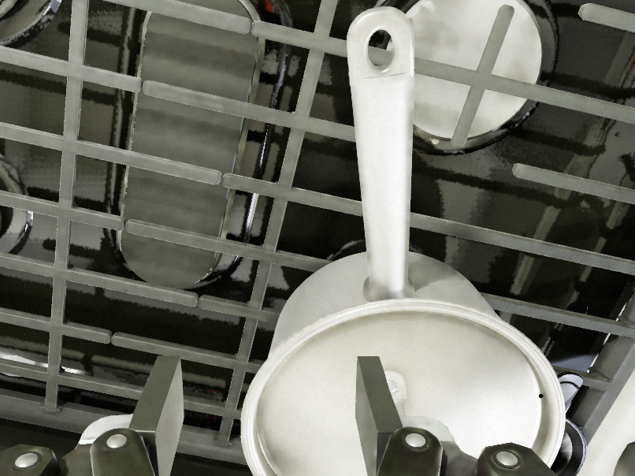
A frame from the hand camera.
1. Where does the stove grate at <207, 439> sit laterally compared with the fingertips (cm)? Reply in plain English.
The TCP must translate sideways to align with the stove grate at <207, 439>, by 6 centimetres to the left.
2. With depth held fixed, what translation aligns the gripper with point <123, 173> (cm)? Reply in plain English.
Centering the claw on point <123, 173> means moving it 12 centimetres to the left and 1 centimetre up.
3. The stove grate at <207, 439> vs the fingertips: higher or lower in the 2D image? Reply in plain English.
In the 2D image, the stove grate at <207, 439> appears lower than the fingertips.
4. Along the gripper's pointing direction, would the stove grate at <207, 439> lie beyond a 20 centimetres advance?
yes
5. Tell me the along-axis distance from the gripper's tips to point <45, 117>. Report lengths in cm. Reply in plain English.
Measured along the approach axis, the fingertips are short of point <45, 117> by 29 centimetres.
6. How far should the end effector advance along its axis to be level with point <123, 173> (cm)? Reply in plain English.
Ignoring sideways offset, point <123, 173> is ahead of the fingertips along the tool axis by 29 centimetres.
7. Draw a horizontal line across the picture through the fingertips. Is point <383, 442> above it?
No.
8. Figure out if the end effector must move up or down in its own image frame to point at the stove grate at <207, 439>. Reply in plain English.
In my own camera frame, to point at the stove grate at <207, 439> I have to go down.
